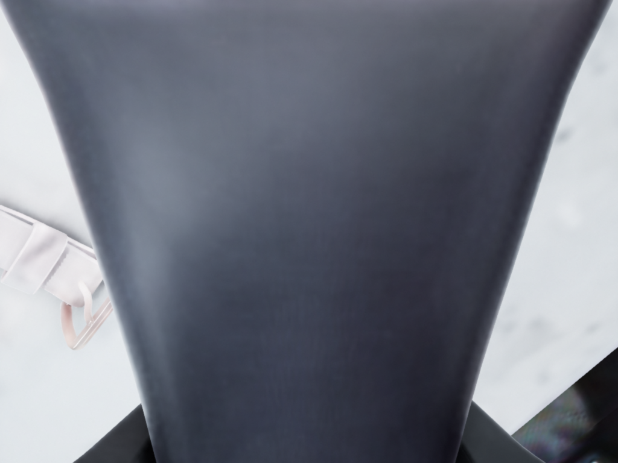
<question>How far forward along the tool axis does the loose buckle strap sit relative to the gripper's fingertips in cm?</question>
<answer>About 8.2 cm along the axis.</answer>
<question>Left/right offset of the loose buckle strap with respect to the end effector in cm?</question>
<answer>From here, 8.1 cm to the left.</answer>
